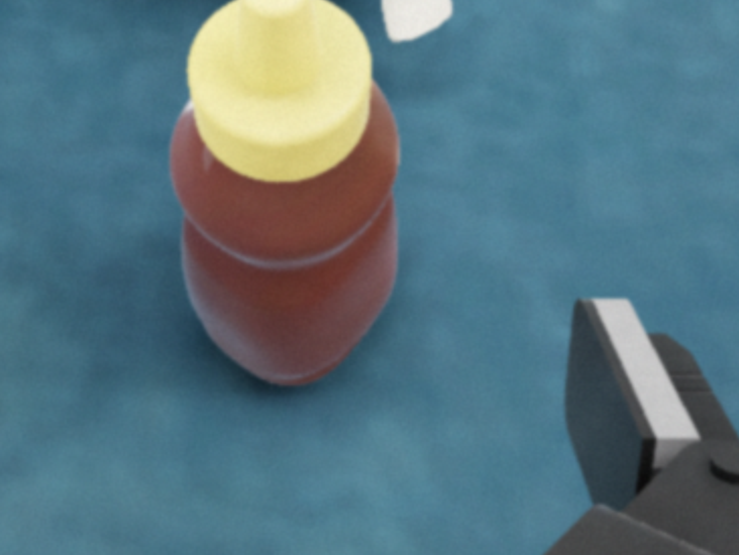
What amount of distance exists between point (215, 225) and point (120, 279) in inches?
4.45

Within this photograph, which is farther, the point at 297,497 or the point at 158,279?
the point at 158,279

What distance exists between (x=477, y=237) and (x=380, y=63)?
72mm

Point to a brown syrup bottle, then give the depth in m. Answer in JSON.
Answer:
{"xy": [281, 321], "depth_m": 0.313}

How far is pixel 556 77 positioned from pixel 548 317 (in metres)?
0.088

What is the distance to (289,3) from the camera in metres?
0.227

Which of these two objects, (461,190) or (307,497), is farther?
(461,190)

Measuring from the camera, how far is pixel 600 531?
0.383 feet

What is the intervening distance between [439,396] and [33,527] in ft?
0.409

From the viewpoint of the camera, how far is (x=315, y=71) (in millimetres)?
249

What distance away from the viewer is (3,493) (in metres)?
0.351

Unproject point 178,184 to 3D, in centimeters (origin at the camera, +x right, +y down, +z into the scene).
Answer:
(-4.5, -2.2, 28.0)

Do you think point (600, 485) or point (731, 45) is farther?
point (731, 45)

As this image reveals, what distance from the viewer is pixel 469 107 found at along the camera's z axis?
16.07 inches

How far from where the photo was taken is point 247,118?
0.248 metres

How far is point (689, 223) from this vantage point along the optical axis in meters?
0.394

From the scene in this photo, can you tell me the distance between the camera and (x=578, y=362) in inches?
6.83

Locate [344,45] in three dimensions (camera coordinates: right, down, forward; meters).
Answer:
(-0.005, -0.050, 0.256)
